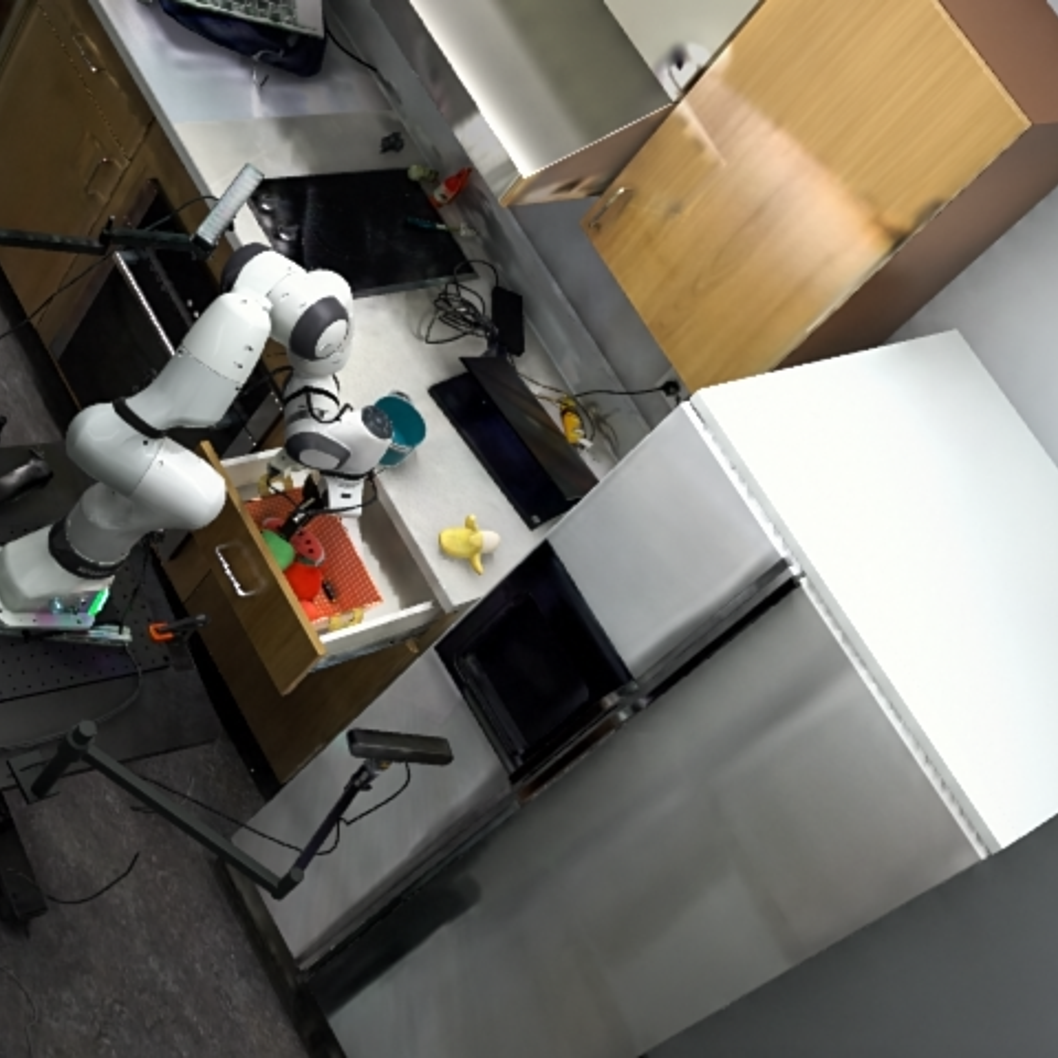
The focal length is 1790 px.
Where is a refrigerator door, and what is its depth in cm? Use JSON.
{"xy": [765, 750], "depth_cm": 262.2}
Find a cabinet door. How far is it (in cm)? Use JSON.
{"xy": [746, 225], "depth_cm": 297.7}
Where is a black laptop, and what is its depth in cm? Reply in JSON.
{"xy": [545, 455], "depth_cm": 348.5}
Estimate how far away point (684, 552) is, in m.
2.658
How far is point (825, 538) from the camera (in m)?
2.561
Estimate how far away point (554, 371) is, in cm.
378.3
